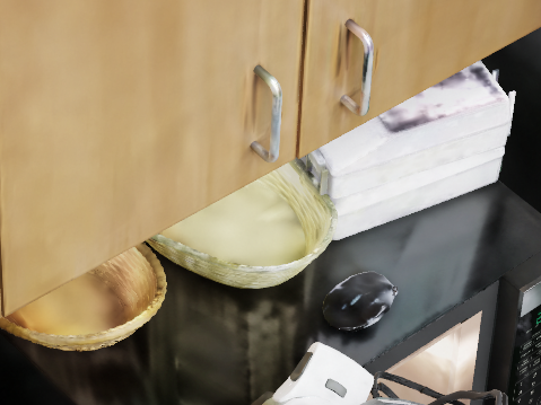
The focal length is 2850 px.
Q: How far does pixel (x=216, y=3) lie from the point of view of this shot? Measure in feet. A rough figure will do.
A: approx. 8 feet
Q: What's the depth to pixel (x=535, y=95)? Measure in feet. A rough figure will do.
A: approx. 10 feet
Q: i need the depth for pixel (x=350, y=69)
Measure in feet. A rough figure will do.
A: approx. 9 feet
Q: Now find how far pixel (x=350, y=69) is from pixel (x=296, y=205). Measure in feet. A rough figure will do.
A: approx. 1 foot
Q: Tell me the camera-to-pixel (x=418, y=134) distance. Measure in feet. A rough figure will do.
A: approx. 9 feet
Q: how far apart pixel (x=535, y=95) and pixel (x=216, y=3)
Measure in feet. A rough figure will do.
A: approx. 2 feet
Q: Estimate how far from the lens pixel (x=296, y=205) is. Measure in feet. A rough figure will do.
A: approx. 10 feet
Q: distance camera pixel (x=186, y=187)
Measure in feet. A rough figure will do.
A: approx. 9 feet
